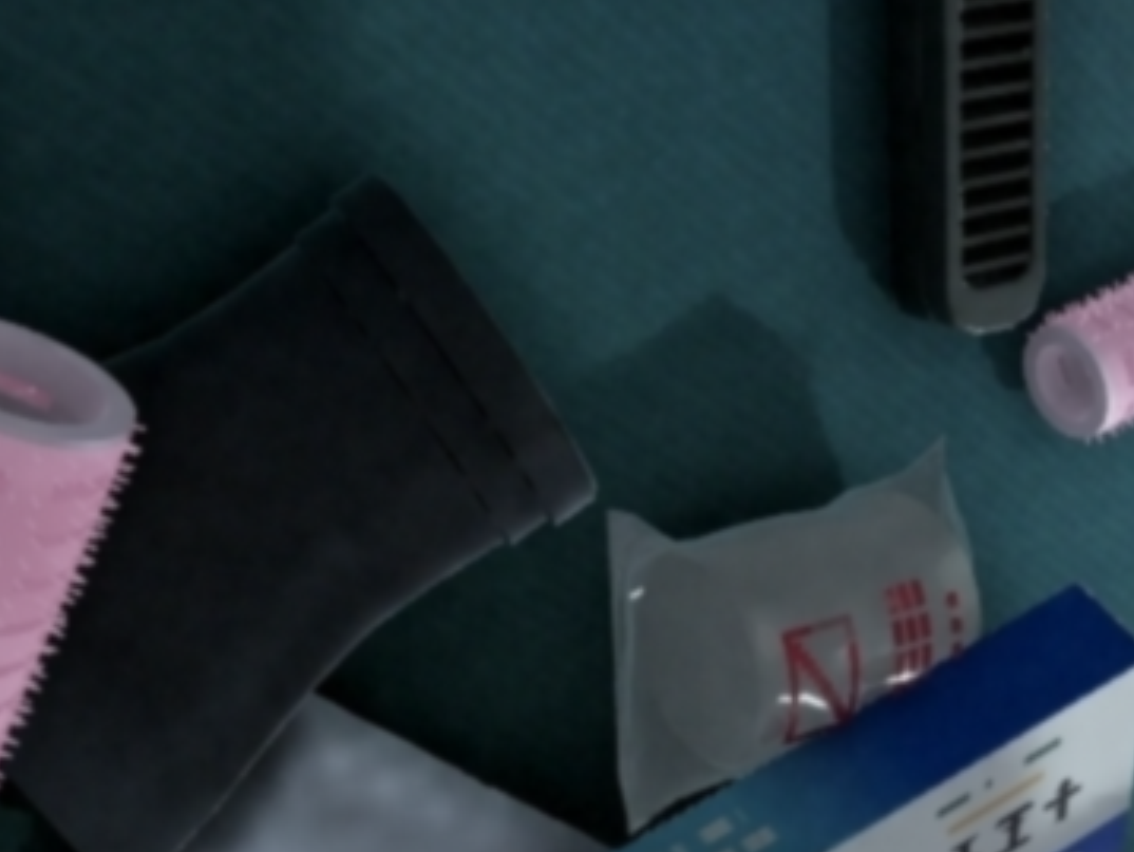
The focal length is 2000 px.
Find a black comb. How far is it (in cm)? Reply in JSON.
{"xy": [996, 267], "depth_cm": 31.6}
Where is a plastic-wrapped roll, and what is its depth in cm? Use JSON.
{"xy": [723, 622], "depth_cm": 28.7}
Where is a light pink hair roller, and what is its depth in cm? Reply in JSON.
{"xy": [1081, 349], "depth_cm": 33.0}
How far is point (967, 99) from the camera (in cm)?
30.3
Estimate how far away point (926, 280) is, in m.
0.315
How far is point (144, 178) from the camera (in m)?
0.254
